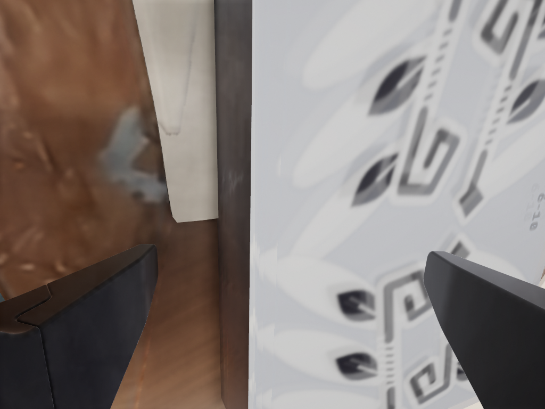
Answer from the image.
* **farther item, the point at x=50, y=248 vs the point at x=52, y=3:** point at x=50, y=248
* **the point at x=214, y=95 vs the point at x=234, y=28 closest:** point at x=234, y=28
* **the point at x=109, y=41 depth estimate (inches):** 4.8
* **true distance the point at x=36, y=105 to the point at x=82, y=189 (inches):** 1.1
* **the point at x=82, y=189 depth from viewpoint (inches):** 5.3
